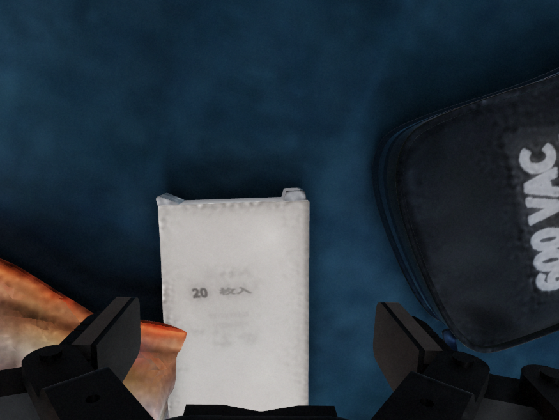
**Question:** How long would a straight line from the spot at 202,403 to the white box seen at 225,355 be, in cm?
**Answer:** 3.0 centimeters

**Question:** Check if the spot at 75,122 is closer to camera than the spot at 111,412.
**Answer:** no

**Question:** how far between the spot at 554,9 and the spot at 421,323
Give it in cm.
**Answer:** 19.4 centimeters

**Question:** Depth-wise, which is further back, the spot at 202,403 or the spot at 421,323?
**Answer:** the spot at 202,403

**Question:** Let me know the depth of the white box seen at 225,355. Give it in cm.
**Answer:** 20.3 centimeters

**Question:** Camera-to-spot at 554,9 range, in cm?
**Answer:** 21.4 centimeters

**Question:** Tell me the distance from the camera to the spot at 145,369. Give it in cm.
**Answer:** 18.7 centimeters

